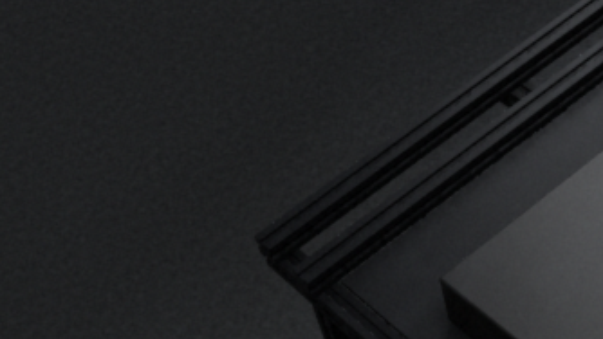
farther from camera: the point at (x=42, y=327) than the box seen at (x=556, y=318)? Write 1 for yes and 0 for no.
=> 1
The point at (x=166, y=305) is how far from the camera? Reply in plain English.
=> 8.8 feet or so.
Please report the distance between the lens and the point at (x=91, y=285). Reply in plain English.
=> The point at (x=91, y=285) sits about 9.0 feet away.
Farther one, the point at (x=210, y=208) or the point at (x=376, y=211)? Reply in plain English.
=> The point at (x=210, y=208), I'd say.
